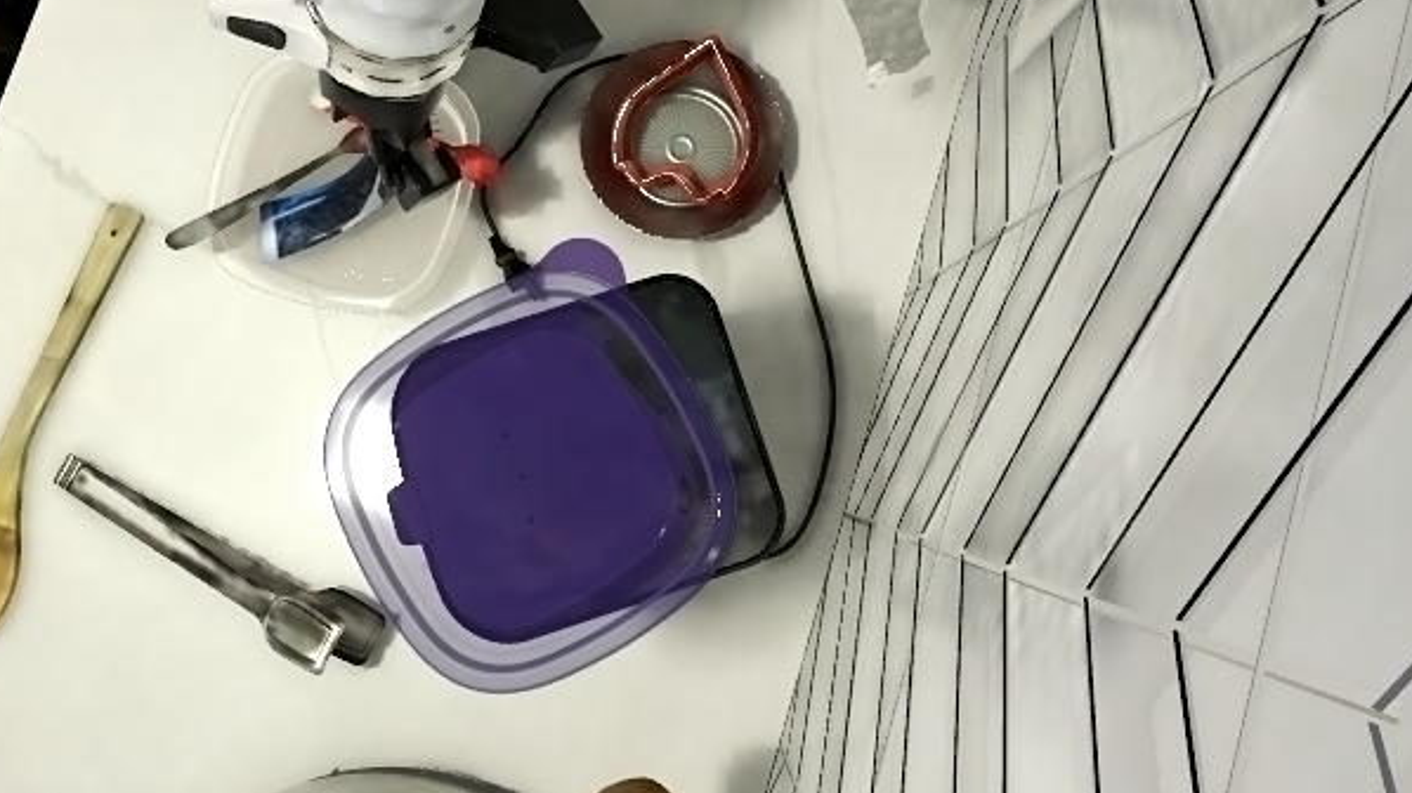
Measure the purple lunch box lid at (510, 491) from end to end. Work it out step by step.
Physical size ≈ 17.1 cm
Edges: (363, 578), (693, 386)
Size in the image = √((693 - 363)² + (578 - 386)²) = 382 px
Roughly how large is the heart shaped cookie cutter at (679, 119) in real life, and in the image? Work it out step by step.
Physical size ≈ 9.6 cm
Edges: (649, 75), (731, 197)
Size in the image = √((731 - 649)² + (197 - 75)²) = 147 px
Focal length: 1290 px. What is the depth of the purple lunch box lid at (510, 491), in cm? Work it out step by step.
Distance from the camera = focal length × physical size / size in the image = 1290 × 17.1 / 382 = 57.7 cm
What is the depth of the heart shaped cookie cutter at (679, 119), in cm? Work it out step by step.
Distance from the camera = focal length × physical size / size in the image = 1290 × 9.6 / 147 = 84.2 cm
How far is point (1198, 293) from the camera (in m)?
0.34
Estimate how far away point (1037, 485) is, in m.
0.43
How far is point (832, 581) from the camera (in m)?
0.80
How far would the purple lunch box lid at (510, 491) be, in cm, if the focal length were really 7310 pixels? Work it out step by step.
Distance from the camera = focal length × physical size / size in the image = 7310 × 17.1 / 382 = 327.2 cm
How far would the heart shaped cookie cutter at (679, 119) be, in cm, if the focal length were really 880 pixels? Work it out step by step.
Distance from the camera = focal length × physical size / size in the image = 880 × 9.6 / 147 = 57.5 cm
